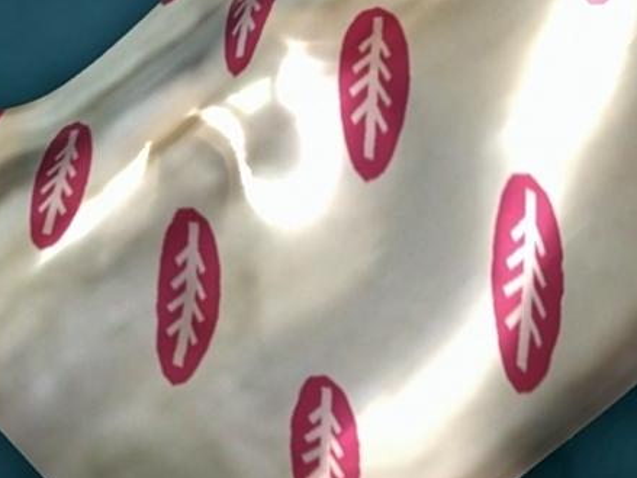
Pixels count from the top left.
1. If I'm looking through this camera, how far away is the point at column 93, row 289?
Approximately 0.125 m.
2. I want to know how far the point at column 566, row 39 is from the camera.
Approximately 0.114 m.
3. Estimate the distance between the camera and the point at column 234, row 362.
Approximately 0.124 m.
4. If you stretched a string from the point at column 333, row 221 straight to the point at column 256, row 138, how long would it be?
Approximately 0.016 m.
